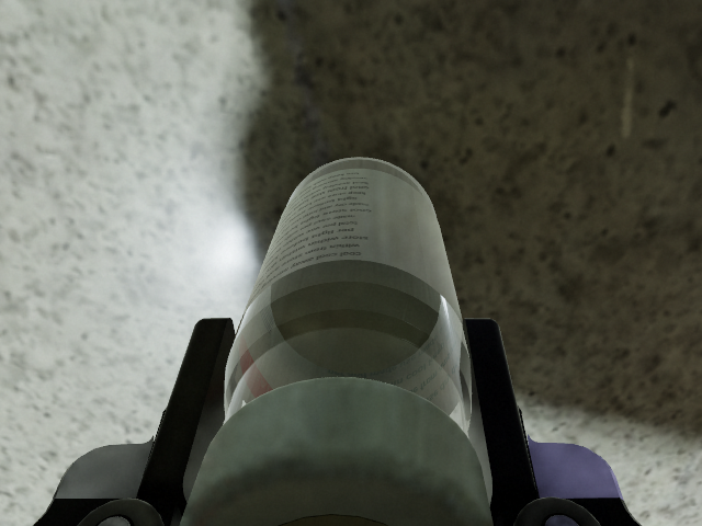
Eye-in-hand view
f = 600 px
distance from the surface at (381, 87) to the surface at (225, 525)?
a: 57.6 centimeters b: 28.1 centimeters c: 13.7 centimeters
c
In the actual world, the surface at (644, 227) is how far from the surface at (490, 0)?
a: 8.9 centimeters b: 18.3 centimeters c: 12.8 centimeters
a
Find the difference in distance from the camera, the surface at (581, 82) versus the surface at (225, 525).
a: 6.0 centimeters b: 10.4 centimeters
b
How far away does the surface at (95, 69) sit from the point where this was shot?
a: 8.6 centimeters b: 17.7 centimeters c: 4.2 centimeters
b
